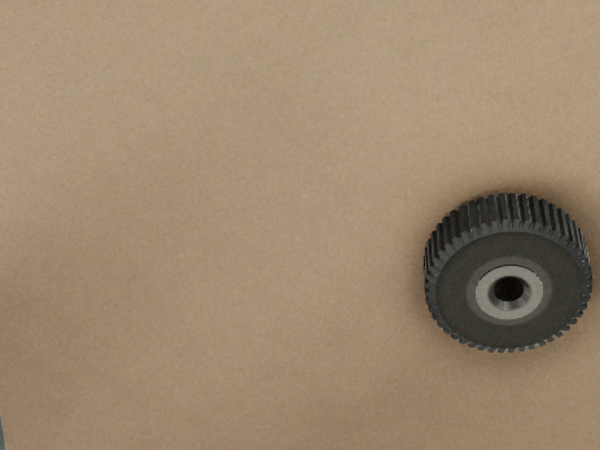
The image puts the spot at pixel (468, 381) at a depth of 224 mm.
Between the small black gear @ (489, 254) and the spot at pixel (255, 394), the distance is 42 mm.
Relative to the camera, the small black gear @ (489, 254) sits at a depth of 203 mm.
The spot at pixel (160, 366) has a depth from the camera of 225 mm.
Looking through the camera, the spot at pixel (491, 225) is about 201 mm away.
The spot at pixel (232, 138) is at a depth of 204 mm.
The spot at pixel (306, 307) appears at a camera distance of 218 mm.
